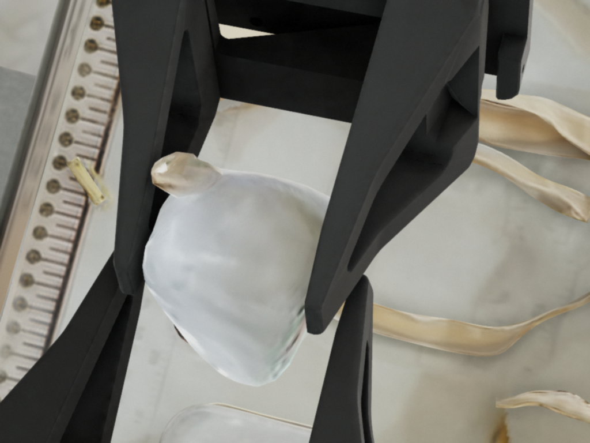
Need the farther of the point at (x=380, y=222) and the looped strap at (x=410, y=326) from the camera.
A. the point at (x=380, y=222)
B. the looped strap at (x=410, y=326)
B
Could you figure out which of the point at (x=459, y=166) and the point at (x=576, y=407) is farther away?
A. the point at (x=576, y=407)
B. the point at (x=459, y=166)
A
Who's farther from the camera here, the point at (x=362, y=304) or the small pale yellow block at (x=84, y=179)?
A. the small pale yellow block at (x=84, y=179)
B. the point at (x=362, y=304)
A
